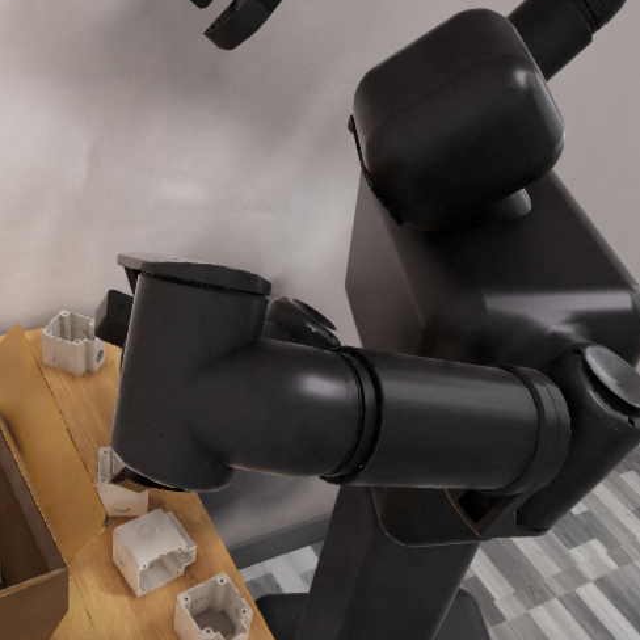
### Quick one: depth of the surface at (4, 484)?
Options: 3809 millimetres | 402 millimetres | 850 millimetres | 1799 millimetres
850 millimetres

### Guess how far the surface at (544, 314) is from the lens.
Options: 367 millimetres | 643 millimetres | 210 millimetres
643 millimetres

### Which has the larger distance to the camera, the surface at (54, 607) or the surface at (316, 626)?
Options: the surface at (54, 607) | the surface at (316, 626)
the surface at (316, 626)

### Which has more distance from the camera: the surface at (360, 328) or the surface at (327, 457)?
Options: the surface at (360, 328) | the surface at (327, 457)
the surface at (360, 328)

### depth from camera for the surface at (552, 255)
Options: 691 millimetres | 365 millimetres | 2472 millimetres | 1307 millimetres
691 millimetres

